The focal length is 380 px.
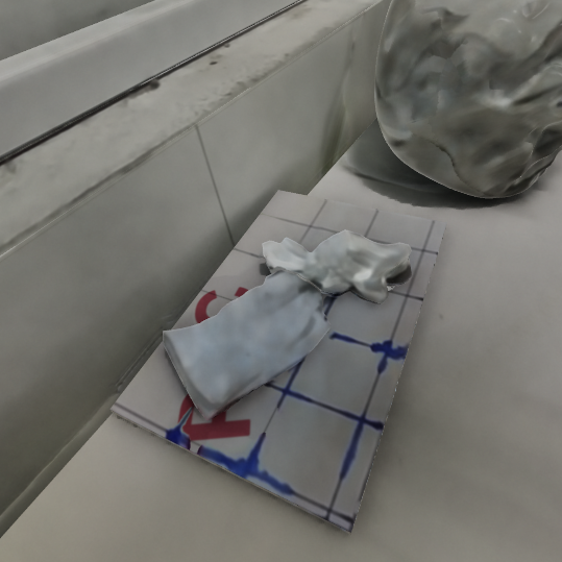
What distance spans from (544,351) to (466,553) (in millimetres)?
82

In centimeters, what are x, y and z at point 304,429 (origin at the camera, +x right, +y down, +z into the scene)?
(0.9, 5.3, 13.2)

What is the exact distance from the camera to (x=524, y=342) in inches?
5.77

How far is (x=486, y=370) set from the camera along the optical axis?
0.141m

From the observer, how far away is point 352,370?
14.4 centimetres

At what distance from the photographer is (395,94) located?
0.635 ft

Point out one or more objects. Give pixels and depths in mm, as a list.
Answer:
- white cloth (259, 339): 155 mm
- crumpled tissue (352, 267): 168 mm

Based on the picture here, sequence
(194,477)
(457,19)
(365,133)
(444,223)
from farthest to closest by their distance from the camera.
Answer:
1. (365,133)
2. (444,223)
3. (457,19)
4. (194,477)

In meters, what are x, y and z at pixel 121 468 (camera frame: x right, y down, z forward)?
(-0.058, 0.069, 0.137)

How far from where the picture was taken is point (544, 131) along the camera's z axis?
0.592 ft

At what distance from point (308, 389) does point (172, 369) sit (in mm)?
58

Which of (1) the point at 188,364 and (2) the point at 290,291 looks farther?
(2) the point at 290,291

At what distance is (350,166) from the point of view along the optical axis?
24.9 centimetres

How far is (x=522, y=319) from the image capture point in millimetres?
154

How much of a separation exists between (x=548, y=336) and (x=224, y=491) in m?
0.139

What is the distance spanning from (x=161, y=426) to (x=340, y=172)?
18.4 centimetres

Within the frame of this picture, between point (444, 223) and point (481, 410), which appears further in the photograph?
point (444, 223)

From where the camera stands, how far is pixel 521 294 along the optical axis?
0.162 m
